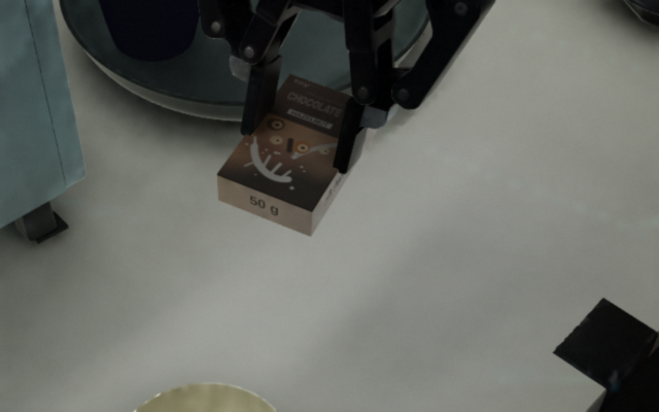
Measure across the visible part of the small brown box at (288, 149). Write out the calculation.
True span ≈ 4.9 cm
Endpoints: (255, 129), (343, 184)
Span in the image = sqrt((343 - 255)^2 + (184 - 129)^2) = 104 px
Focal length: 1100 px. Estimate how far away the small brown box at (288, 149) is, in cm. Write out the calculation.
Depth = focal length * true span / span in the image = 1100 * 4.9 / 104 = 51.8 cm
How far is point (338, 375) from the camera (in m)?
0.574
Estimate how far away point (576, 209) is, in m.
0.658
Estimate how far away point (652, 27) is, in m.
0.777
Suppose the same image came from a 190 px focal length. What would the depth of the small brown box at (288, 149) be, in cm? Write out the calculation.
Depth = focal length * true span / span in the image = 190 * 4.9 / 104 = 9.0 cm
